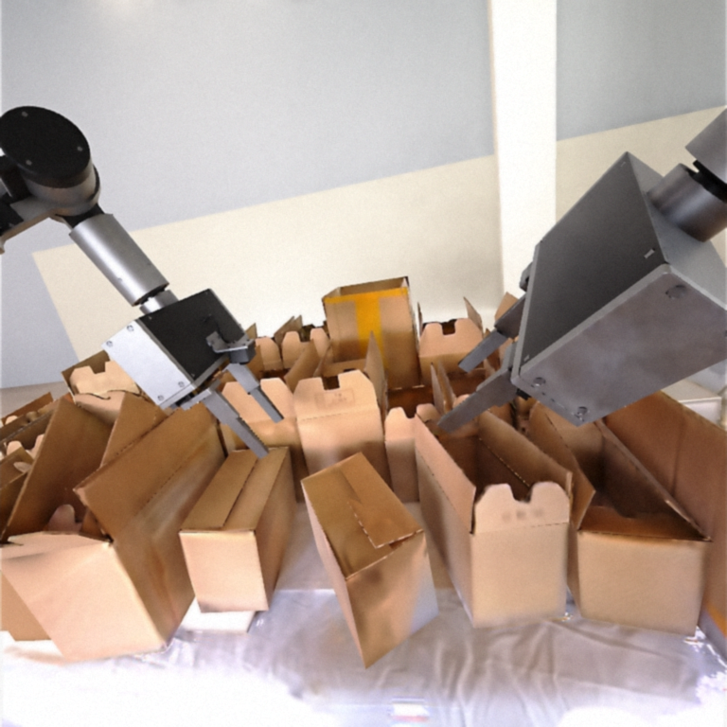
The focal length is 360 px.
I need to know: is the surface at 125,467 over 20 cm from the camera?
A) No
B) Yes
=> B)
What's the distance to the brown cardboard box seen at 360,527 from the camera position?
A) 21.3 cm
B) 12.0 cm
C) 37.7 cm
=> C)
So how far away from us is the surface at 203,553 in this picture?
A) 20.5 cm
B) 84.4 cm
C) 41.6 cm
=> C)
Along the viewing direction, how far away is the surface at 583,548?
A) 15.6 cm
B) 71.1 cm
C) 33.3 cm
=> C)
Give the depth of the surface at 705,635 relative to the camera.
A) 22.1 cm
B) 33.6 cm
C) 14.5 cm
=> B)
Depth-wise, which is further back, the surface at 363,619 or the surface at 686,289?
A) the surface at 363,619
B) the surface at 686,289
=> A)
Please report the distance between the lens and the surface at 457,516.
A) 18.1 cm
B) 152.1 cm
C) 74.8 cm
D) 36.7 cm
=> D)
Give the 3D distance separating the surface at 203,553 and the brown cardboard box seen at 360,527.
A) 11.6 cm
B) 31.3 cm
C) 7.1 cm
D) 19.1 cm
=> D)
